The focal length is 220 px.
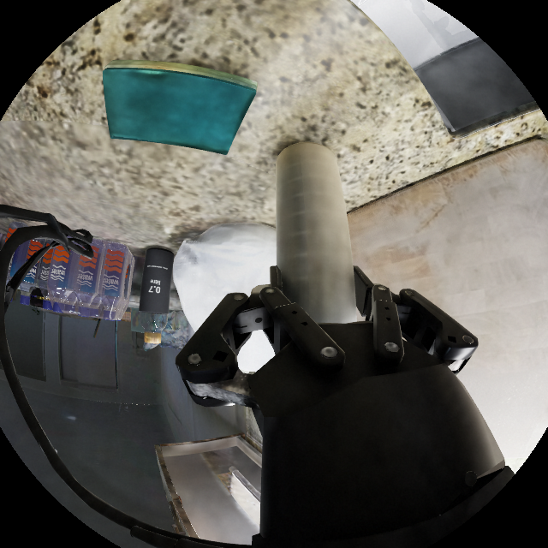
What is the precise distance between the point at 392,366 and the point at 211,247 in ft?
0.96

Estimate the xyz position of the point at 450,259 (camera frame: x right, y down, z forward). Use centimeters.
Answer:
(19.9, -1.7, 18.6)

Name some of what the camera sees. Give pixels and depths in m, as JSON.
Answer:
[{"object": "dark bottle", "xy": [150, 295], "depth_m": 0.426}, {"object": "green sponge", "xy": [175, 102], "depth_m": 0.110}]

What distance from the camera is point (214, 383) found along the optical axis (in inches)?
2.86

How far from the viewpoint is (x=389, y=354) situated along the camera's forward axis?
66mm

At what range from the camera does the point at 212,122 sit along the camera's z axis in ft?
0.44

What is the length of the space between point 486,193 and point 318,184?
19.6 centimetres

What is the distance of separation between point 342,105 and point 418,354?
0.18m

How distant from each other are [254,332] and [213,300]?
0.247 feet

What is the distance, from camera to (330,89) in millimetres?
117

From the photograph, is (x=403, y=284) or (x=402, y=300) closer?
(x=402, y=300)

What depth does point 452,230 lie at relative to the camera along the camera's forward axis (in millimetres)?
181

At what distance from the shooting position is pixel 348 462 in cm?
2.7

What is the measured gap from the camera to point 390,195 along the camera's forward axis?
24.1cm

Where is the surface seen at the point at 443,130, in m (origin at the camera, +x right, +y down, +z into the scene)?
(0.161, -0.136, 0.127)

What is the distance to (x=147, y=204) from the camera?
27.4 centimetres

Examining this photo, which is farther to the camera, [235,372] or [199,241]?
[199,241]

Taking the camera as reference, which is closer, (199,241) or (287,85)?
(287,85)
